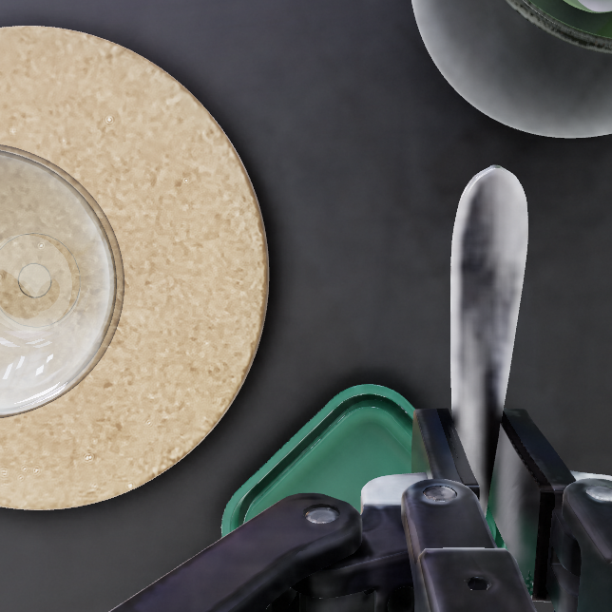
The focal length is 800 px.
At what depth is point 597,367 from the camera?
0.292 meters

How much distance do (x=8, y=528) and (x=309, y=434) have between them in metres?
0.128

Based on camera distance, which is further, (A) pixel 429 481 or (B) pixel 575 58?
(B) pixel 575 58

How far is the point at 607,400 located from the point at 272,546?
21.9 centimetres

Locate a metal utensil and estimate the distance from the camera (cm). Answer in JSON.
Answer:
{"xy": [482, 288], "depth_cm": 14.4}

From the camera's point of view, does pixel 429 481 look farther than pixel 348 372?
No

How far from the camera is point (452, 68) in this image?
23.5 centimetres

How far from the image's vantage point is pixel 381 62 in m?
0.295

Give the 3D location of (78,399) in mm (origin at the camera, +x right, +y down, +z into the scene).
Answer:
(-86, 36, 302)

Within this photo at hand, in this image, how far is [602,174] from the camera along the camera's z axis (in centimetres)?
28.9

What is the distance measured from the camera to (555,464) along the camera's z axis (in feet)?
0.447

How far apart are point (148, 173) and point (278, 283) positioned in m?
0.063

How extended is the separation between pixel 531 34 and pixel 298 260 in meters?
0.134

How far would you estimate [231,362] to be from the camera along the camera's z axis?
0.295m

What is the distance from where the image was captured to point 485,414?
6.01 inches

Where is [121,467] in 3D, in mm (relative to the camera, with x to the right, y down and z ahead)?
(-70, 61, 302)

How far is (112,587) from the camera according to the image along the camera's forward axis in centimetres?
31.5

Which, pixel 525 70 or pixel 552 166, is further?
pixel 552 166
